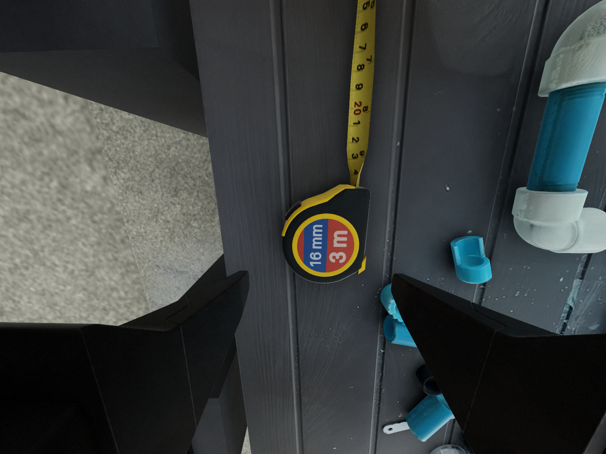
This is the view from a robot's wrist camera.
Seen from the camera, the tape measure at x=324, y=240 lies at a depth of 13.2 cm.
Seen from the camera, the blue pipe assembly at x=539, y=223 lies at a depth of 13.4 cm.
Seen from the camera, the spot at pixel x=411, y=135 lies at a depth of 14.7 cm.
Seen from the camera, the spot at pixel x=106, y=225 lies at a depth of 93.5 cm.
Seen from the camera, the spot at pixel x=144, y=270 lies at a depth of 99.5 cm.
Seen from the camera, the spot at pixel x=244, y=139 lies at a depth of 14.9 cm.
